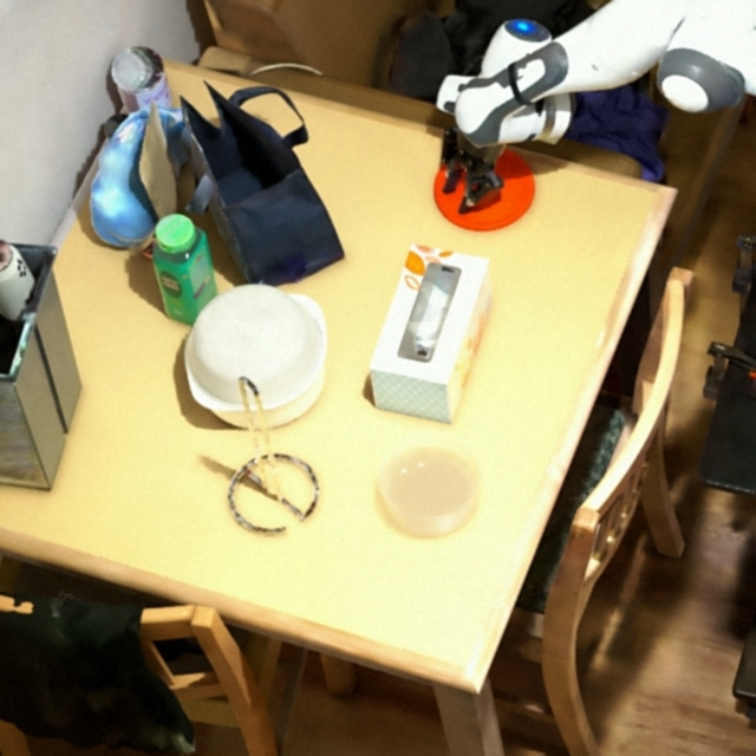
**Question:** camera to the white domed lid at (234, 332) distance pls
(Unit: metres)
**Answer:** 4.44 meters

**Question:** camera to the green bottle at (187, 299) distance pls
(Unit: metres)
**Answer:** 4.57 meters

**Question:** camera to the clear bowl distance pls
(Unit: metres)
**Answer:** 4.45 meters

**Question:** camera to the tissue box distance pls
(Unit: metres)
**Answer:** 4.47 meters

